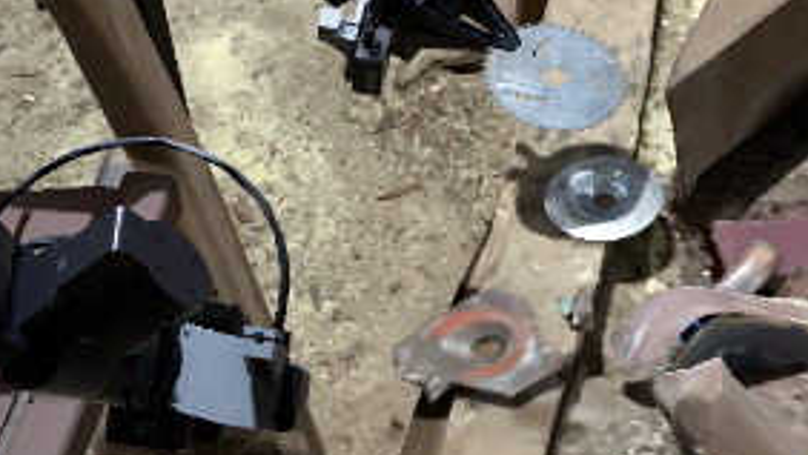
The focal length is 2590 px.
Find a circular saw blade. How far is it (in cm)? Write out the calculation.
Pixel: (565, 104)
Opposite edges: (484, 78), (627, 78)
Size in the image = 627 - 484 = 143 px
Actual size: about 11.2 cm
Depth = focal length * actual size / size in the image = 2590 * 11.2 / 143 = 202.9 cm
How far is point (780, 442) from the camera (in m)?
1.882
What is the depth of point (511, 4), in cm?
277.3
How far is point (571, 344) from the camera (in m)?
1.954
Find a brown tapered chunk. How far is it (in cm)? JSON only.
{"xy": [726, 430], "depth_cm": 186.8}
